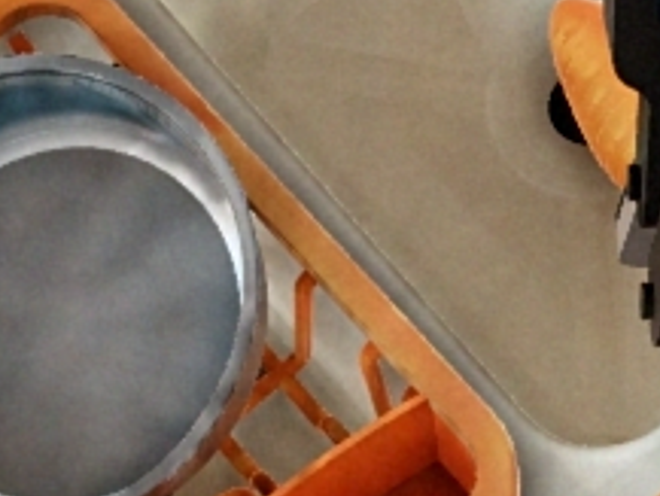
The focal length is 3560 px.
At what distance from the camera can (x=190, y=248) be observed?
0.728m

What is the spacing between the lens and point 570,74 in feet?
2.563

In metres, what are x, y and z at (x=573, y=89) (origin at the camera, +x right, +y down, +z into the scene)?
(0.053, -0.035, 0.780)

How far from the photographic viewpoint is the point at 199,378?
0.721 meters

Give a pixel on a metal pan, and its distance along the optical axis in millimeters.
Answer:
(22,339), 733 millimeters

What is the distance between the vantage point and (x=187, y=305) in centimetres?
72.5

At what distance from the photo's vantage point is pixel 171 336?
724mm

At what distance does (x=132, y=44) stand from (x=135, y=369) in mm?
68

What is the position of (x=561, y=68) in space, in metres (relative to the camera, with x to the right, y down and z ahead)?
(0.051, -0.039, 0.786)

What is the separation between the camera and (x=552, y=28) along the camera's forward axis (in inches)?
31.11

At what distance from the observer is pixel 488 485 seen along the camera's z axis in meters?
0.696

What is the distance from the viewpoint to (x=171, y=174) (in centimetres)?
73.3
